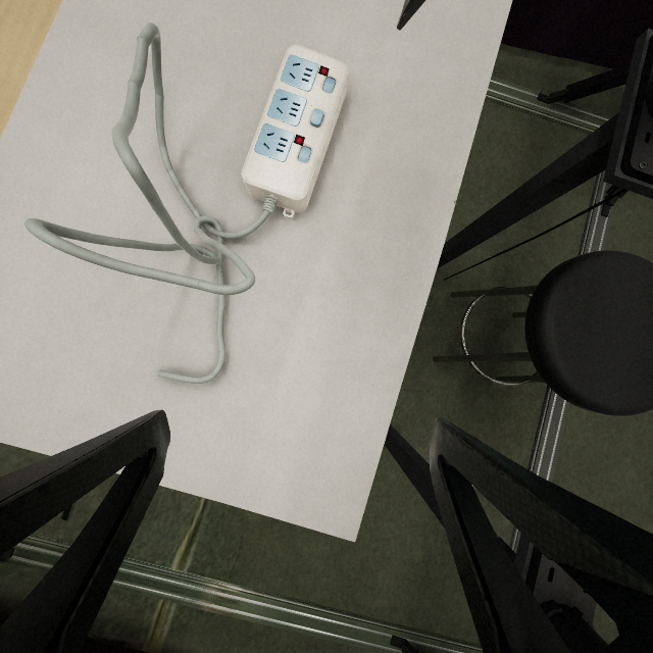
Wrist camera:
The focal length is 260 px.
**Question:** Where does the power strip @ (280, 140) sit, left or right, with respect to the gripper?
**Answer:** Looks like left.

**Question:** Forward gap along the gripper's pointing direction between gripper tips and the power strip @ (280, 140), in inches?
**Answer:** 9.9 inches or so.

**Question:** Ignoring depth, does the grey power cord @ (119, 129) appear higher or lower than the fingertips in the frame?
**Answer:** The grey power cord @ (119, 129) is higher in the frame.

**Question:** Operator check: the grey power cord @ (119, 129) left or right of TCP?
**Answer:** Left, judging by the image.

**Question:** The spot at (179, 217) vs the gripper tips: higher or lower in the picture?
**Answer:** In the picture, the spot at (179, 217) appears higher than the gripper tips.

